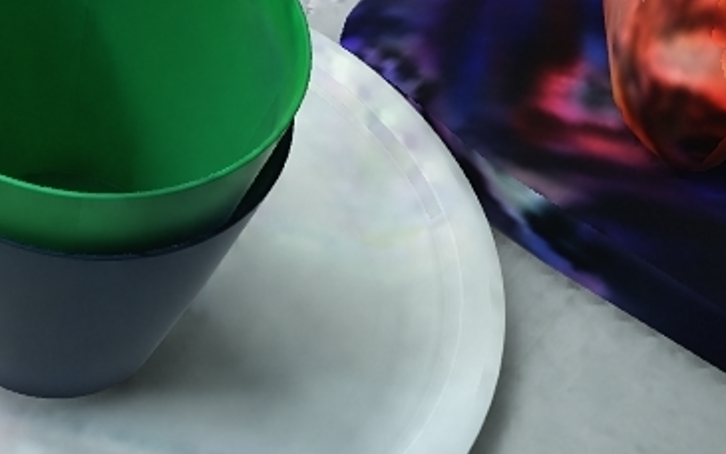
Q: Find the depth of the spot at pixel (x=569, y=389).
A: ~331 mm
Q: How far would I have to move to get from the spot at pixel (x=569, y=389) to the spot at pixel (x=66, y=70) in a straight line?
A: ~148 mm
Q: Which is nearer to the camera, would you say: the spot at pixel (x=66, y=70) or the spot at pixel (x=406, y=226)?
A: the spot at pixel (x=66, y=70)
